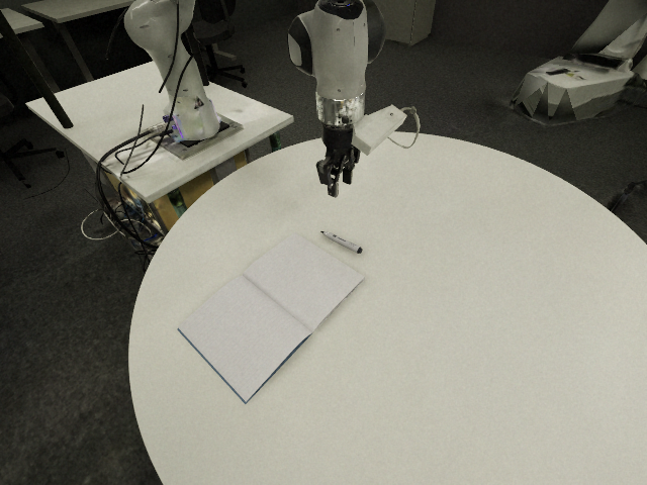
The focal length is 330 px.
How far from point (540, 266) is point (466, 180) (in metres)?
0.334

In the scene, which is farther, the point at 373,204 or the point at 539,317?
the point at 373,204

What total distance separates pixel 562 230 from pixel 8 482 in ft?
6.264

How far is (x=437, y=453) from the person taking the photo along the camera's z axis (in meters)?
0.528

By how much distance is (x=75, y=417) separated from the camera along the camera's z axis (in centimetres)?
127.7

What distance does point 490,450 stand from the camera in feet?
1.731

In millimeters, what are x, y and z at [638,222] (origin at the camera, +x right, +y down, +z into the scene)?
(1720, -108, 1823)

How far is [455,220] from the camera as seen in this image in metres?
0.875

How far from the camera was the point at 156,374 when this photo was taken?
0.634m

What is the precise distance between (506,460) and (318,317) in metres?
0.386

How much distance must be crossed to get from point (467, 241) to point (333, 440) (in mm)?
546

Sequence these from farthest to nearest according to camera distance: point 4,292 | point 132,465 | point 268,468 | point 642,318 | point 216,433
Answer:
point 4,292 > point 132,465 > point 642,318 > point 216,433 > point 268,468

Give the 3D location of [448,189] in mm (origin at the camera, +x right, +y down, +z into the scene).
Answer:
(360, -153, 962)

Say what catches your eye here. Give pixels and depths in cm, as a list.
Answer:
- white open book (233, 342): 66.2 cm

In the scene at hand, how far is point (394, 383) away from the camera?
60.3cm

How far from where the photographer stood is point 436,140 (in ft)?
3.731

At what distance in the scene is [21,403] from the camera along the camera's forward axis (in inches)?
52.00

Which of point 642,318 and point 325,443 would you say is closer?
point 325,443
